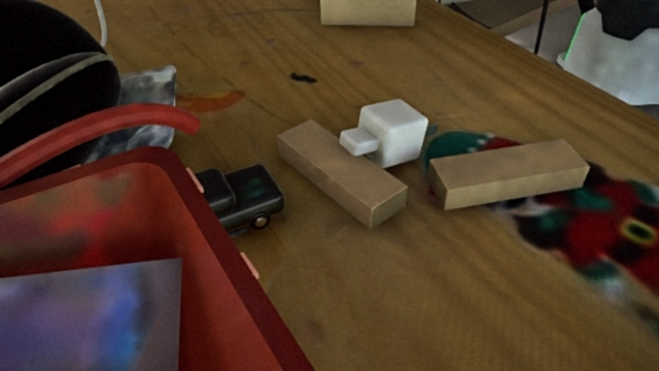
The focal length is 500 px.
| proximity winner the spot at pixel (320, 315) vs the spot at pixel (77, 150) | the spot at pixel (320, 315) |
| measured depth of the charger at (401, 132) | 10.0 in |
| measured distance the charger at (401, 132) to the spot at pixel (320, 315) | 4.0 in |
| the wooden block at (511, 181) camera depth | 9.6 in |
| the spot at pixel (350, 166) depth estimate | 9.9 in |
